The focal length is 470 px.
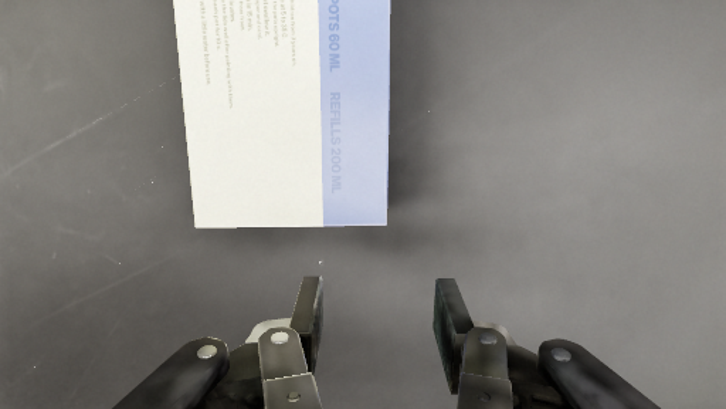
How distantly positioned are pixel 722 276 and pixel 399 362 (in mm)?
162

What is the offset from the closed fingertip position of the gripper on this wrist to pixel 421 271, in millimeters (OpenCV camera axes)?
(23, -3, 49)

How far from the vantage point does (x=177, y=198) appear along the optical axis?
0.703 ft

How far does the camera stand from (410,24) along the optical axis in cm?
19.7

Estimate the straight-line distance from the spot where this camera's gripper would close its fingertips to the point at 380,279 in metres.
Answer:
0.05

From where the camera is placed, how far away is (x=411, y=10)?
195mm

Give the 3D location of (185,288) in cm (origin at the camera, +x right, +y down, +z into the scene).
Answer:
(-8.6, 4.1, 22.5)

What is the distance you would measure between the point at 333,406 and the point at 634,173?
0.18 meters

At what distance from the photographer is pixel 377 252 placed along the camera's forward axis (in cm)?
22.1

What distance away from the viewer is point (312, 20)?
155 millimetres

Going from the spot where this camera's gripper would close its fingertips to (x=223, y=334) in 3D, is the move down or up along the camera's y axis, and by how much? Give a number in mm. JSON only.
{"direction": "down", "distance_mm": 29}

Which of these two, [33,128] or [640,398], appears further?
[33,128]

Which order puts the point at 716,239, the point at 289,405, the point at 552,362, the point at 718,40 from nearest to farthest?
the point at 289,405 < the point at 552,362 < the point at 718,40 < the point at 716,239

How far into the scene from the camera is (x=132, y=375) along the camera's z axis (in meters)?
0.24

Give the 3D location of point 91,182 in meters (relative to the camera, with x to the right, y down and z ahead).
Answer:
(-0.123, -0.010, 0.212)

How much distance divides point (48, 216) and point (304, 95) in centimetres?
14.3

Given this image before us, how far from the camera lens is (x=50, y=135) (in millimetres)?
207

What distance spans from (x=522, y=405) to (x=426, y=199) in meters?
0.11

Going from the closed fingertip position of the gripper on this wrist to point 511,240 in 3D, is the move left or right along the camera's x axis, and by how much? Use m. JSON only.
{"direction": "right", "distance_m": 0.065}

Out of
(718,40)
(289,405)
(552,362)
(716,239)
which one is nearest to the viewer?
(289,405)

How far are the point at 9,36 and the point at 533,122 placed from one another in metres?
0.23

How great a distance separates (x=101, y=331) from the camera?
0.756ft

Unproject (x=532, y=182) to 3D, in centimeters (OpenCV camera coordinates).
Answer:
(7.8, -1.0, 21.4)

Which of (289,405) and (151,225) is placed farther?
(151,225)

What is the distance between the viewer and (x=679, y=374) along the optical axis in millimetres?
239

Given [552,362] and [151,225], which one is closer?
[552,362]

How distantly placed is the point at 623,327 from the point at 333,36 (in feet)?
0.65
